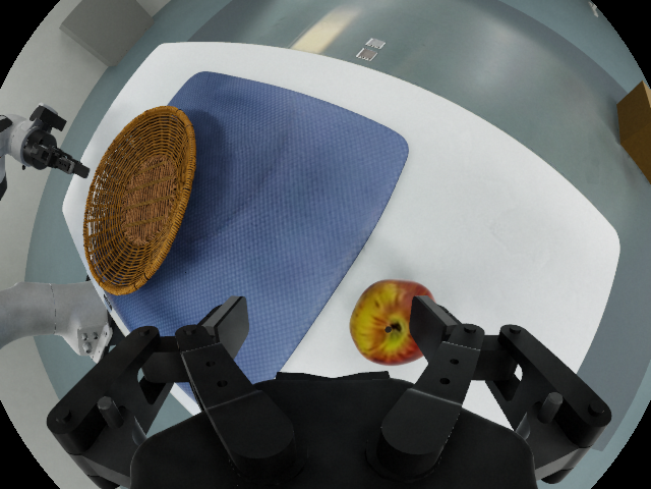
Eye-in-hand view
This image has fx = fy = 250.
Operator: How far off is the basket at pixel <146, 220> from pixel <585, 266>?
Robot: 61.3 cm
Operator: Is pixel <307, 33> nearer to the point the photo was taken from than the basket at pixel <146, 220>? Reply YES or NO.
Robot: NO
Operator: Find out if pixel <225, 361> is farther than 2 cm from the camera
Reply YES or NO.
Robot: YES
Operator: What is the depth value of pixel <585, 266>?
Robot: 19.2 cm
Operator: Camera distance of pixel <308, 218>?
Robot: 26.0 cm
